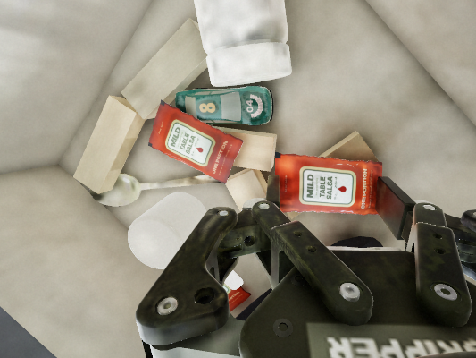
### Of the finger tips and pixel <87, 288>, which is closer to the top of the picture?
the finger tips

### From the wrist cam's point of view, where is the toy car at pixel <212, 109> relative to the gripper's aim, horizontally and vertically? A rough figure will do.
3 in to the left; 2 in up

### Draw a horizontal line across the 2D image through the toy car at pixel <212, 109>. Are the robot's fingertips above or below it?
below

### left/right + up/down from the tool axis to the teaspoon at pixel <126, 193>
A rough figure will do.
6 in to the left; 1 in down

